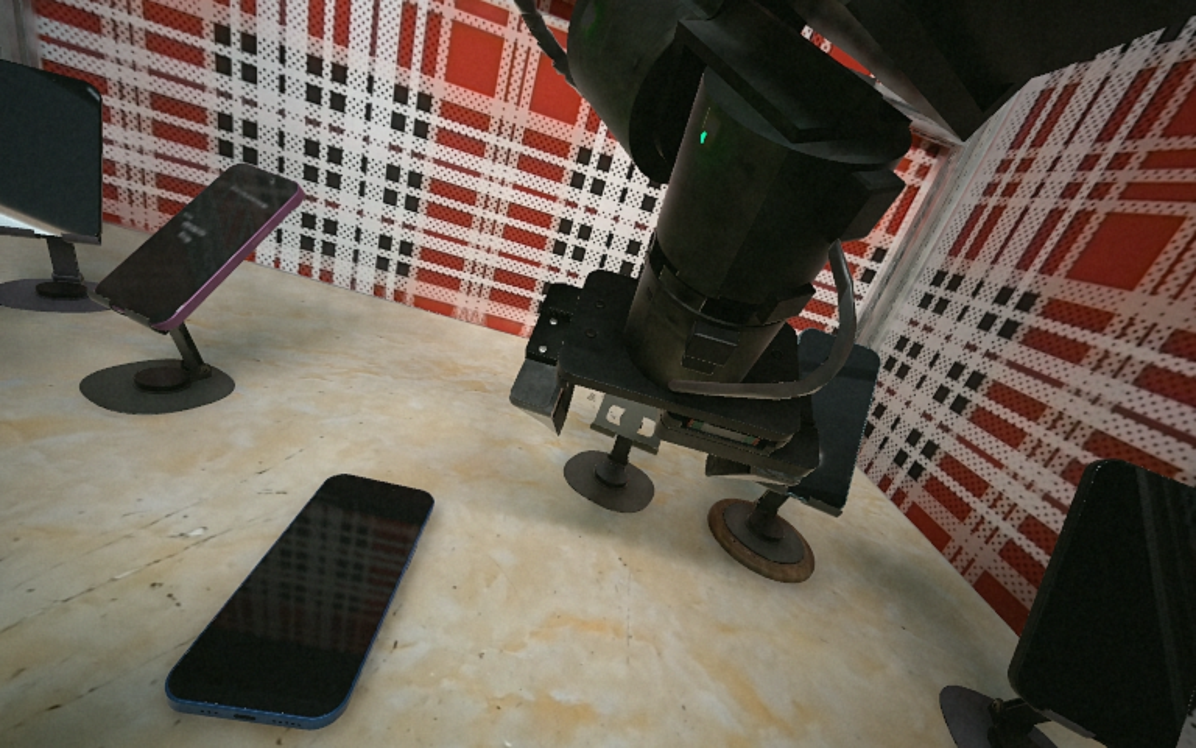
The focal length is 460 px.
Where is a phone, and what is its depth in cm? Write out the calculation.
Pixel: (204, 261)
Opposite edges: (132, 311), (270, 173)
Apparent span = √((270 − 132)² + (311 − 173)²) = 195 px
Physical span ≈ 14.2 cm
Depth = focal length × physical span ÷ apparent span = 460 × 14.2 ÷ 195 = 33.5 cm
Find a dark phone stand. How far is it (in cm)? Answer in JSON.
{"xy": [165, 381], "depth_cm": 35.3}
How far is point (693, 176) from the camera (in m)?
0.13
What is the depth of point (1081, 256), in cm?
48.7
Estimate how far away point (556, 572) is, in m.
0.31
